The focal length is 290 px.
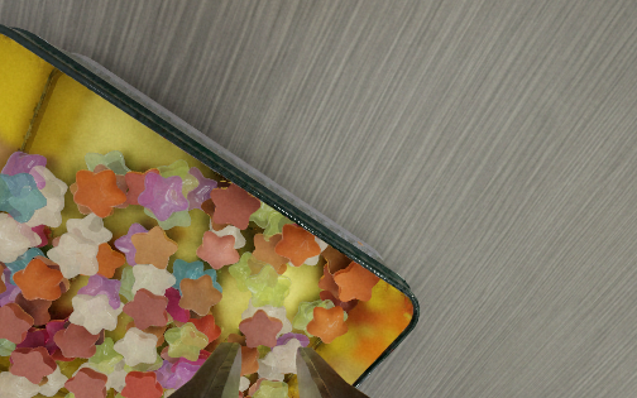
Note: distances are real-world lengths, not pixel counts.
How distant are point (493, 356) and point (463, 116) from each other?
138mm

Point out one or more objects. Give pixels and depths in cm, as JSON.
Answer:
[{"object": "white jelly star", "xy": [68, 255], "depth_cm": 10.2}]

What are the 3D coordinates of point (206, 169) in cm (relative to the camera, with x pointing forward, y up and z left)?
(12.6, 1.2, 5.2)

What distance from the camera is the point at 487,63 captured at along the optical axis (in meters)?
0.145

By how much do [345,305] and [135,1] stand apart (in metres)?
0.157

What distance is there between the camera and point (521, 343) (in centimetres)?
18.2

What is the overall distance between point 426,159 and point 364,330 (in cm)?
8.4

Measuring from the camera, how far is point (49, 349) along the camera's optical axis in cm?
11.3

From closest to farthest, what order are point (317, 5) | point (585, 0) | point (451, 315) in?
point (317, 5)
point (585, 0)
point (451, 315)

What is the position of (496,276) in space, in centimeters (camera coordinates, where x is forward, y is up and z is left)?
(16.9, -4.3, -8.9)

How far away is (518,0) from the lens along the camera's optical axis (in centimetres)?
14.3

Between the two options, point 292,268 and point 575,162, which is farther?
point 575,162

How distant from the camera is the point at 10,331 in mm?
101

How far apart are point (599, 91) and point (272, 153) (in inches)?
5.63

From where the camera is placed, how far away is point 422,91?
142 mm

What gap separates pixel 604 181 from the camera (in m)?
0.168

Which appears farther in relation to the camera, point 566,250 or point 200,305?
point 566,250

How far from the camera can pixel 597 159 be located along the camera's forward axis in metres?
0.165
